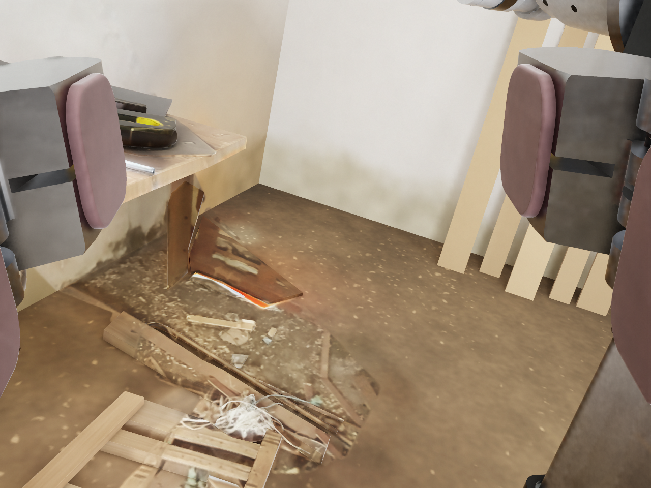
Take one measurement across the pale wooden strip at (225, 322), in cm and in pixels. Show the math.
Physical size ≈ 23.1 cm
Edges: (187, 317), (255, 327)
Size in pixels = sqrt((255 - 187)^2 + (327 - 317)^2) = 69 px
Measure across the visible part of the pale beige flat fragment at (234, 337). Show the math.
Physical size ≈ 10.0 cm
Edges: (217, 335), (247, 340)
Size in pixels = sqrt((247 - 217)^2 + (340 - 335)^2) = 30 px
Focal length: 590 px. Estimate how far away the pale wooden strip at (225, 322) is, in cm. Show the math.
Depth = focal length * physical size / size in pixels = 590 * 23.1 / 69 = 197.5 cm
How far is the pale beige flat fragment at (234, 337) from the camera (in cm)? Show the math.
Depth = focal length * physical size / size in pixels = 590 * 10.0 / 30 = 196.7 cm
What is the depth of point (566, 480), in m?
0.49
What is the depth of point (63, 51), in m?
1.68
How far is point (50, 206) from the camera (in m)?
0.11
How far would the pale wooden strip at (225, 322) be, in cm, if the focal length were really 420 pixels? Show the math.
Depth = focal length * physical size / size in pixels = 420 * 23.1 / 69 = 140.6 cm
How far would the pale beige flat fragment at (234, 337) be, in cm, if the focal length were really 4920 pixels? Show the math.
Depth = focal length * physical size / size in pixels = 4920 * 10.0 / 30 = 1640.0 cm
